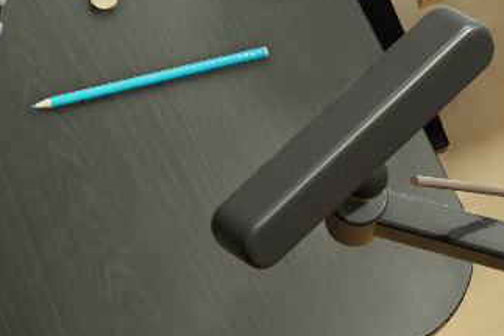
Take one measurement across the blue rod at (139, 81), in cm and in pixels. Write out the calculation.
True size ≈ 17.5 cm
Edge pixels: (31, 107), (266, 51)
Apparent size = √((266 − 31)² + (107 − 51)²) = 242 px
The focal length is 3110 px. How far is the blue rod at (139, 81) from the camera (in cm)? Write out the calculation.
Depth = focal length × true size / apparent size = 3110 × 17.5 / 242 = 224.9 cm
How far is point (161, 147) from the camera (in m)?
2.234
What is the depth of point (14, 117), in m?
2.242
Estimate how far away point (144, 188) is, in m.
2.224
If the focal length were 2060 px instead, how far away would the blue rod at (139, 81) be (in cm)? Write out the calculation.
Depth = focal length × true size / apparent size = 2060 × 17.5 / 242 = 149.0 cm
